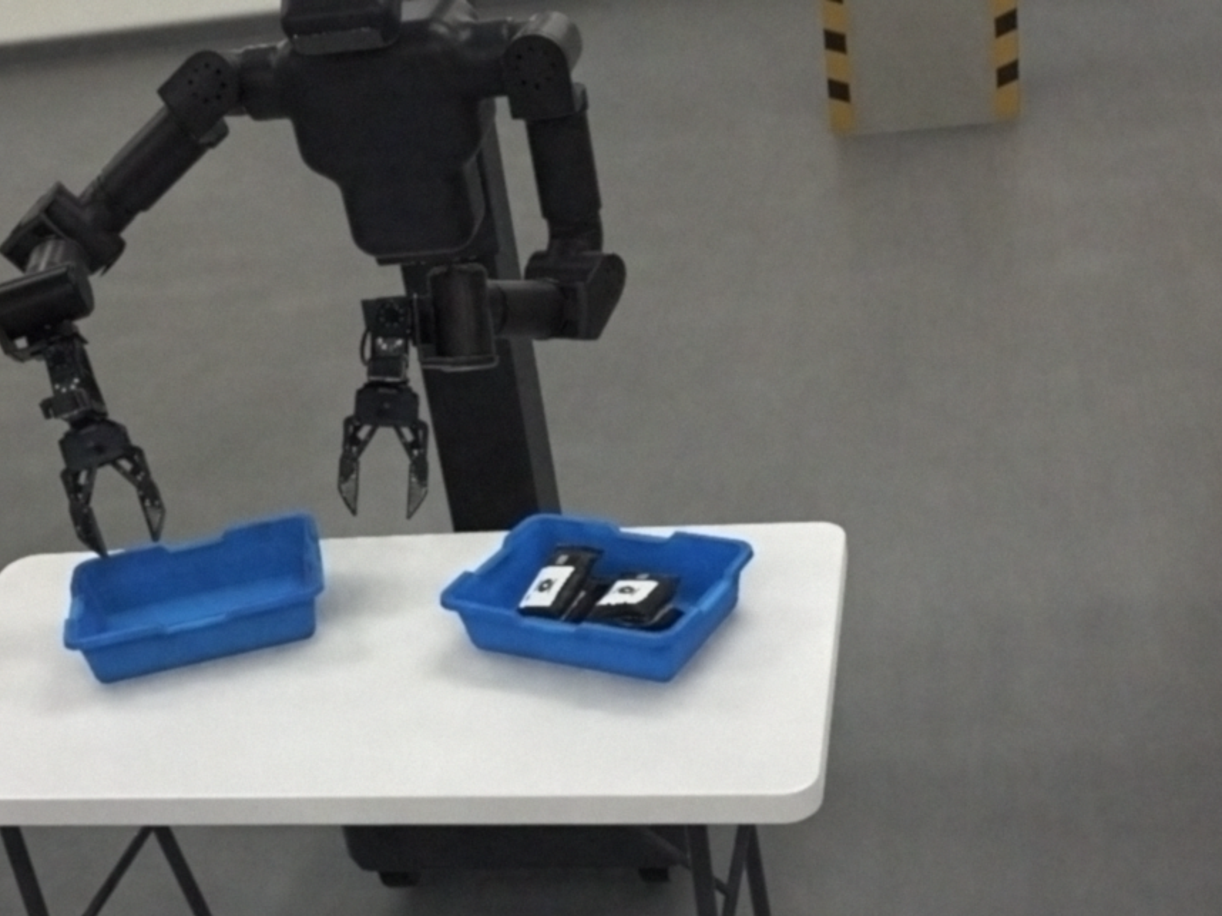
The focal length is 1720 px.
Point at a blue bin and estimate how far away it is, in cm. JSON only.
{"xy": [171, 630], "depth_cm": 207.4}
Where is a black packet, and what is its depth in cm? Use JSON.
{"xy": [567, 584], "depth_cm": 203.0}
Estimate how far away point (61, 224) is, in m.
2.367
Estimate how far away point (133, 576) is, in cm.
227.3
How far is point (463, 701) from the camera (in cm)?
196.8
